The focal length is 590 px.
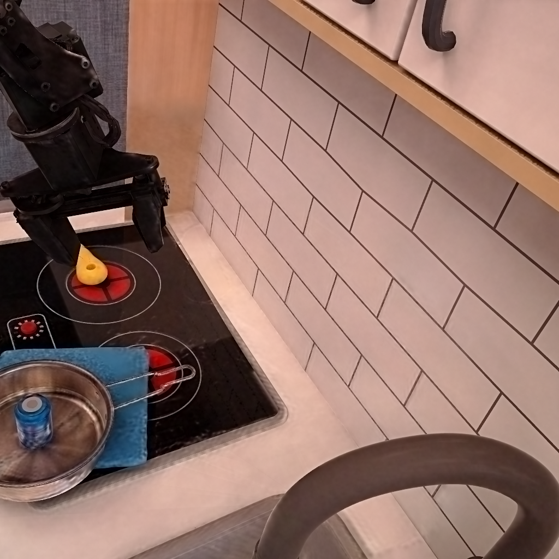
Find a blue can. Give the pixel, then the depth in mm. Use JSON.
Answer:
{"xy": [35, 427], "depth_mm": 380}

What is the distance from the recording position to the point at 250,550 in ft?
1.33

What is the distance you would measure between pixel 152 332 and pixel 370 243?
0.696 ft

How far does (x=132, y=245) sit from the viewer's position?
588mm

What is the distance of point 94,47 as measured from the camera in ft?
2.01

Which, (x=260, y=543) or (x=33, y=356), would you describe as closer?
(x=260, y=543)

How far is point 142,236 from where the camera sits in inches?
15.19

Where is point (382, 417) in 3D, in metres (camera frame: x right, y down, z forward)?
(0.075, 0.100, 0.426)

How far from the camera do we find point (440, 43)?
22.7 centimetres

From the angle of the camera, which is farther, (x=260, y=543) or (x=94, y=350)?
(x=94, y=350)

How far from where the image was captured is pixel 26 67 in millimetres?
290

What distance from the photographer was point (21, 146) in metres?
0.64

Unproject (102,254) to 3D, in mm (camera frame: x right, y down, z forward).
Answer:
(-170, -24, 569)

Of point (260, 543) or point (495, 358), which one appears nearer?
point (260, 543)

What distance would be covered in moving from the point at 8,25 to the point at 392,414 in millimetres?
327

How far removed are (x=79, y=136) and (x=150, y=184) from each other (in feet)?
0.16

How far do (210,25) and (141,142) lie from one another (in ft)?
0.41

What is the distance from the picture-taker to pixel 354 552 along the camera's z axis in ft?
1.28
